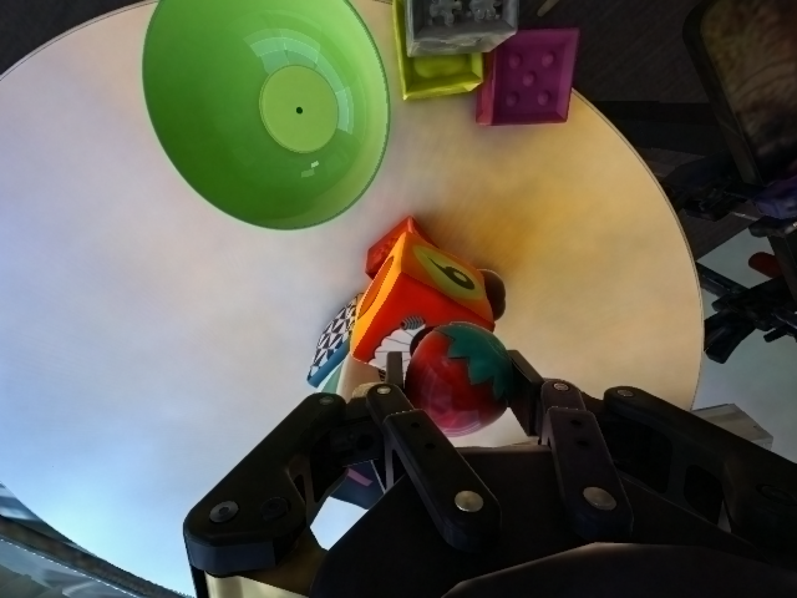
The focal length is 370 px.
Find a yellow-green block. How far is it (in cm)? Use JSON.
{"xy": [440, 80], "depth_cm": 25.2}
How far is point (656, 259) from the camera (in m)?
0.368
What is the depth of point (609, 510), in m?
0.069
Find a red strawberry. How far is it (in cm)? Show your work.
Pixel: (465, 394)
Opposite edges: (421, 342), (502, 414)
Size in pixels = sqrt((502 - 421)^2 + (414 - 342)^2) = 108 px
Real size ≈ 4.3 cm
Depth = focal length * real size / size in pixels = 370 * 4.3 / 108 = 14.7 cm
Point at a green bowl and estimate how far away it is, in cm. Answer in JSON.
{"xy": [284, 75], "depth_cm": 29.3}
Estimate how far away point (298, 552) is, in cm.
7.6
